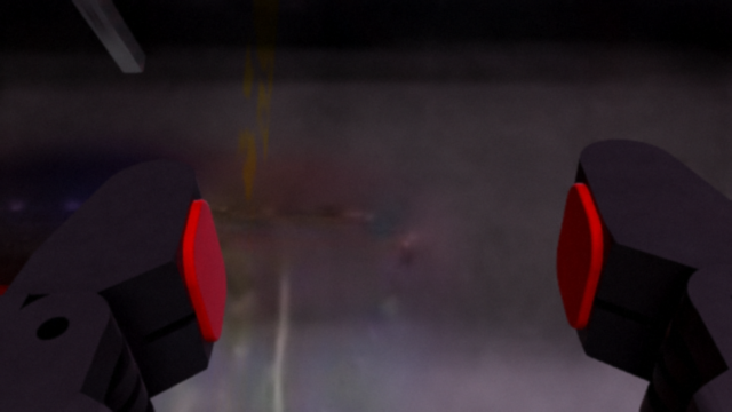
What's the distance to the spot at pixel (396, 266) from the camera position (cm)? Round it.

83 cm

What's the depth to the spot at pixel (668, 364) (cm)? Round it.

12 cm

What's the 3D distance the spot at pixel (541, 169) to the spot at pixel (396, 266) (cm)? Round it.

27 cm

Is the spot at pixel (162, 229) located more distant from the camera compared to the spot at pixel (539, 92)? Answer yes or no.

No

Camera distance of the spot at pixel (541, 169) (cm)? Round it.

88 cm

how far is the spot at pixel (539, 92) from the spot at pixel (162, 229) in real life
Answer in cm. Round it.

88 cm

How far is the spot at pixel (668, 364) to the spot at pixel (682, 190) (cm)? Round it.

4 cm

